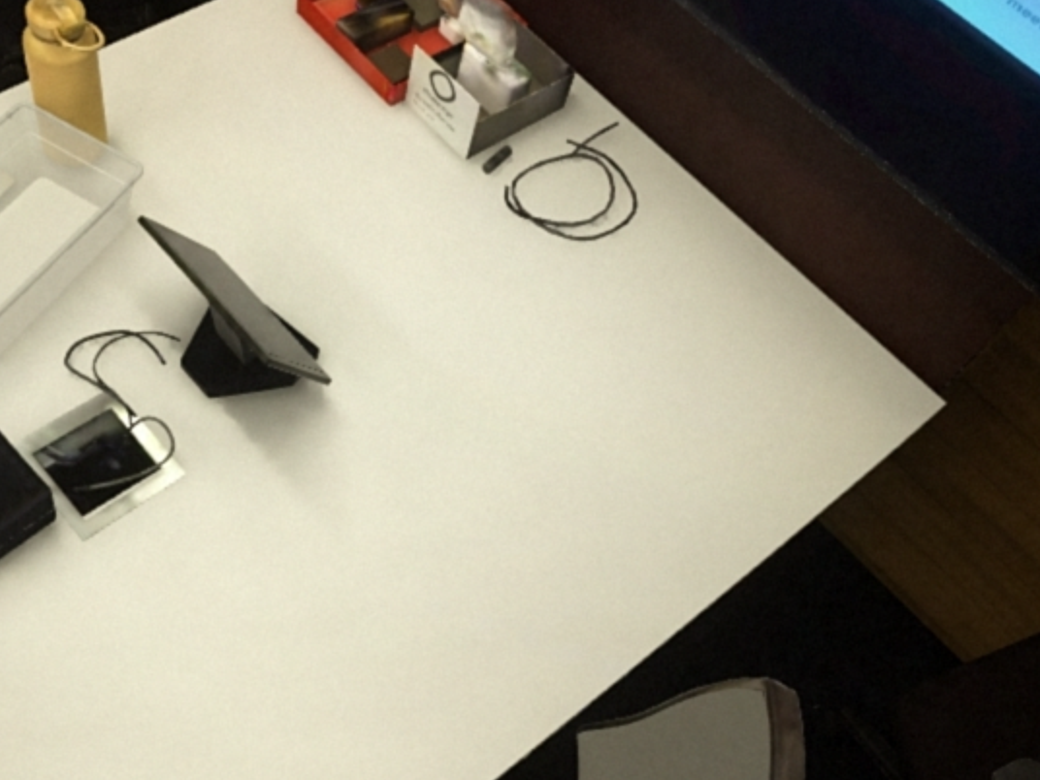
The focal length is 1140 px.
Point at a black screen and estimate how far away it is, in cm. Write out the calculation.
Position in the image: (229, 330)
Edges: (180, 359), (248, 286)
Size in pixels = √((248 − 180)² + (359 − 286)²) = 100 px
Physical size ≈ 12.8 cm
Distance from the camera = focal length × physical size ÷ size in pixels = 1140 × 12.8 ÷ 100 = 145.9 cm
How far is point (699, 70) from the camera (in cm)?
168.0
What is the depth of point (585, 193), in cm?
173.4
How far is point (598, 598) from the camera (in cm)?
140.8
